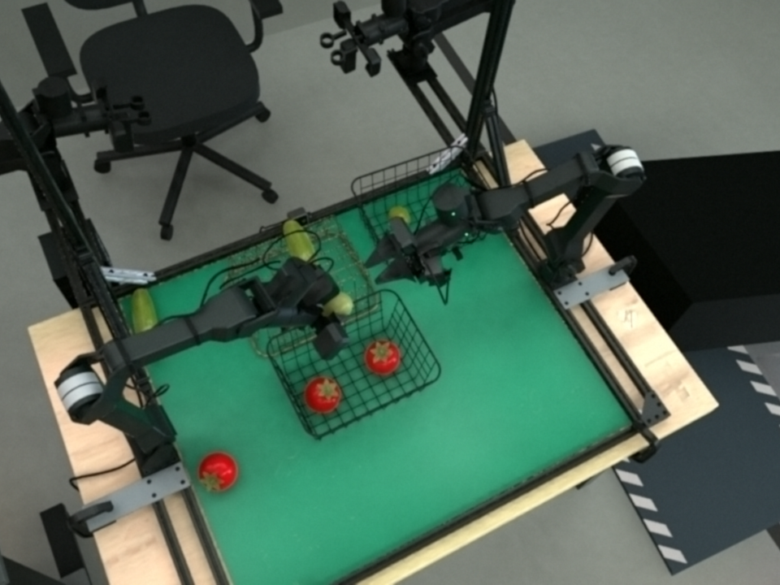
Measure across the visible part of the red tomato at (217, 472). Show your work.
Actual size ≈ 7.1 cm
Endpoints: (216, 451), (218, 490)
Size in the image = √((218 − 216)² + (490 − 451)²) = 39 px
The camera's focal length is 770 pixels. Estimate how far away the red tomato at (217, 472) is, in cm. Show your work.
Depth = focal length × actual size ÷ size in the image = 770 × 7.1 ÷ 39 = 140.2 cm
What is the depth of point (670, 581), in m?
2.169
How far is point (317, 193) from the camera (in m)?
2.706
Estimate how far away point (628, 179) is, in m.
1.363
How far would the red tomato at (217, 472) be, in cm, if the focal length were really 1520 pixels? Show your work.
Depth = focal length × actual size ÷ size in the image = 1520 × 7.1 ÷ 39 = 276.7 cm
